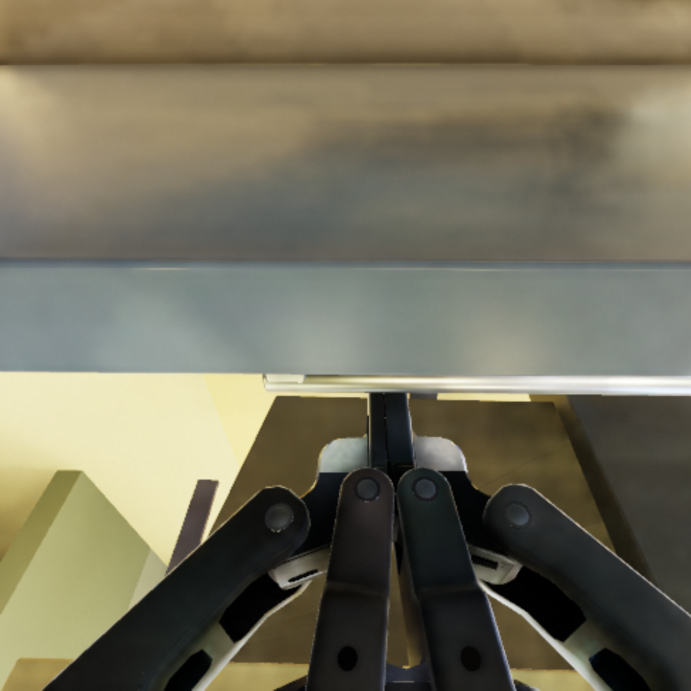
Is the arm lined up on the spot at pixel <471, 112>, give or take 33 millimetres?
no
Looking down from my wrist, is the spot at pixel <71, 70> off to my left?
yes
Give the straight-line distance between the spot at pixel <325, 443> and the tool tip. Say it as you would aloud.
one hundred forty-five millimetres
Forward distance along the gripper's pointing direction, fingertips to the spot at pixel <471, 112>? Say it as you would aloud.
twenty-nine millimetres
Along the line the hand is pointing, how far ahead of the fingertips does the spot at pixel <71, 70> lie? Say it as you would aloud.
eighty-eight millimetres
